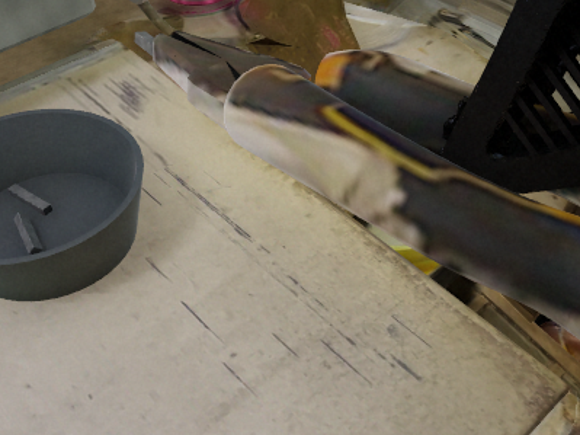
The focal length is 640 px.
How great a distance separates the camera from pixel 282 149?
15.3 cm

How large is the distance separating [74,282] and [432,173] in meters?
0.171

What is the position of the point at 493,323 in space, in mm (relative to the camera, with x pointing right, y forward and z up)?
(212, 648, -111)

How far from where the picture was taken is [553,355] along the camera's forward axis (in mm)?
608

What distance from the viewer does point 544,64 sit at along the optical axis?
14.5 centimetres

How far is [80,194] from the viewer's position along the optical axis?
29.3 cm

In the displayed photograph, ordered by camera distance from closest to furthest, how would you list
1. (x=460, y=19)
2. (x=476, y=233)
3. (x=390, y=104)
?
(x=476, y=233) → (x=390, y=104) → (x=460, y=19)

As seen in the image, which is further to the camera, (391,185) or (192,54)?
(192,54)

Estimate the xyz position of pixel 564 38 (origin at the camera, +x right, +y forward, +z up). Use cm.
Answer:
(6.3, 14.5, 4.1)

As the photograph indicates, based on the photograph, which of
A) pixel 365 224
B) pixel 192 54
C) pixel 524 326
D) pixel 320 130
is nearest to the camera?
pixel 320 130

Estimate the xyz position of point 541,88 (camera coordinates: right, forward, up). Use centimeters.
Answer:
(5.9, 14.9, 3.0)

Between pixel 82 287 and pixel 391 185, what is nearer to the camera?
pixel 391 185

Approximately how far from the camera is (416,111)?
176 mm

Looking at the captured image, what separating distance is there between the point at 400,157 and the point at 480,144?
0.122 feet

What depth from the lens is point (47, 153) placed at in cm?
29.8

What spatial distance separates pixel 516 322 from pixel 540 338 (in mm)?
27

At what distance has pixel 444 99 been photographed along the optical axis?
0.172 m

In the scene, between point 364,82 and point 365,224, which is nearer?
point 364,82

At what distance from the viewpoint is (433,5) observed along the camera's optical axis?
903 millimetres

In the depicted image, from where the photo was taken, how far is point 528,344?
623 millimetres

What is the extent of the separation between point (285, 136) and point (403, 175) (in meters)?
0.033

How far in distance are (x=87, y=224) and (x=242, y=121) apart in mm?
141

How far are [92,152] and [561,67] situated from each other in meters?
0.206
